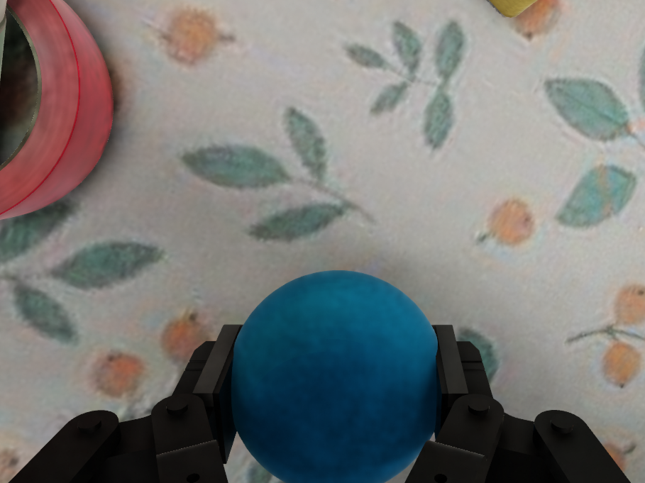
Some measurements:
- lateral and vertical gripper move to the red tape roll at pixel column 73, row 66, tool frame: left: 3.6in and up: 3.1in
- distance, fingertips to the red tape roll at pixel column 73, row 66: 5.2in
